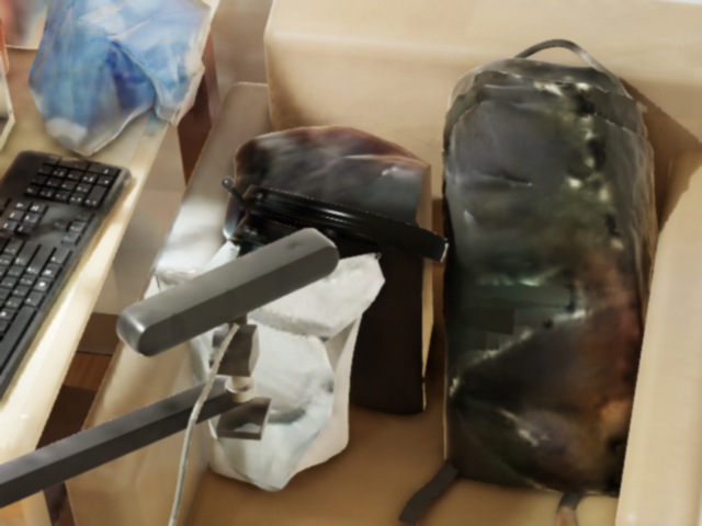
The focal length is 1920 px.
Q1. camera to the blue plastic bag at (134, 48) distance pls
Use meters.
A1. 2.31 m.

Q2. Using depth, how far is the black backpack at (551, 298) from the blue plastic bag at (134, 48)? Use meters.
A2. 0.58 m.

Q3. Distance, the spot at (520, 328) to the spot at (437, 309)? Use meters.
A3. 0.30 m.

Q4. Need depth of the black backpack at (551, 298) from the camera. Use meters.
A4. 2.26 m.

Q5. What is the direct line distance between the spot at (309, 168) and the spot at (314, 186)? Use meters.
A5. 0.04 m.

Q6. Is the spot at (15, 148) at a shallower depth than the spot at (183, 172)? (Y/N)
A6. Y.

Q7. Depth to the spot at (437, 309), please. Use meters.
A7. 2.55 m.

